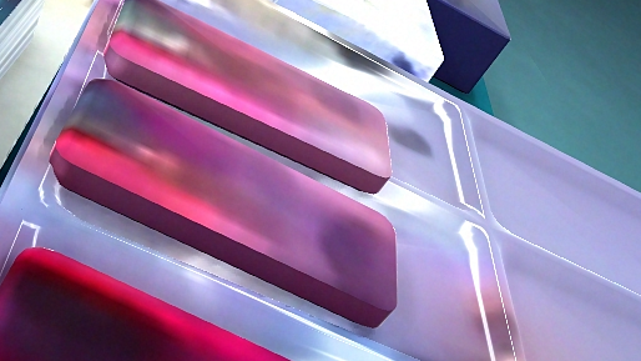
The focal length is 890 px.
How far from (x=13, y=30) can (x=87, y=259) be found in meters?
0.31

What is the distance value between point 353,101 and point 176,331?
167 mm

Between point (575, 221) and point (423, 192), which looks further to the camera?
point (575, 221)

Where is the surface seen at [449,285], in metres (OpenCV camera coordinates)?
(0.048, 0.039, 0.331)

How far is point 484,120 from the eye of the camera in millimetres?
445

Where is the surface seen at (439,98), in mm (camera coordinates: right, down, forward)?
(58, -40, 437)

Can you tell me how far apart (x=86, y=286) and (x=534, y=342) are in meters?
0.18

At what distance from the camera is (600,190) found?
18.30 inches

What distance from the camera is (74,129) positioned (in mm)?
261

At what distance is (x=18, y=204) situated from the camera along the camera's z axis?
239mm

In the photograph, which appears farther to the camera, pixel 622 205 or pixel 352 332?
pixel 622 205

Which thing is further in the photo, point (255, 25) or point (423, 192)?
point (255, 25)

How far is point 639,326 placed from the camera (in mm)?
384

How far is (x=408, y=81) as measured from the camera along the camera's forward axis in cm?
43.2

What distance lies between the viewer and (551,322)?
13.73 inches

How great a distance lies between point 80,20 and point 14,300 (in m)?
0.46

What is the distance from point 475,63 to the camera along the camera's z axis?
914 mm

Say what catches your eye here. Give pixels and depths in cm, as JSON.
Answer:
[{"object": "phone", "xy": [182, 181], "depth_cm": 27.0}]
